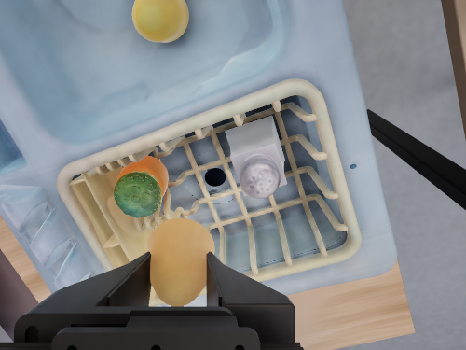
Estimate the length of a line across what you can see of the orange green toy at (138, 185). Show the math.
Real span ~ 3.5 cm
Edges: (117, 177), (163, 194)
Span in the image = sqrt((163 - 117)**2 + (194 - 177)**2) = 49 px
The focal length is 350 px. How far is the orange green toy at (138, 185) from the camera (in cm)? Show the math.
Depth = focal length * real span / span in the image = 350 * 3.5 / 49 = 25.0 cm
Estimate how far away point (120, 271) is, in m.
0.14
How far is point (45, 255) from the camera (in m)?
0.25
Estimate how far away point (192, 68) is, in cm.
26.3
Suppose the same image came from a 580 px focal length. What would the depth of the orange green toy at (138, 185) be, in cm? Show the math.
Depth = focal length * real span / span in the image = 580 * 3.5 / 49 = 41.4 cm
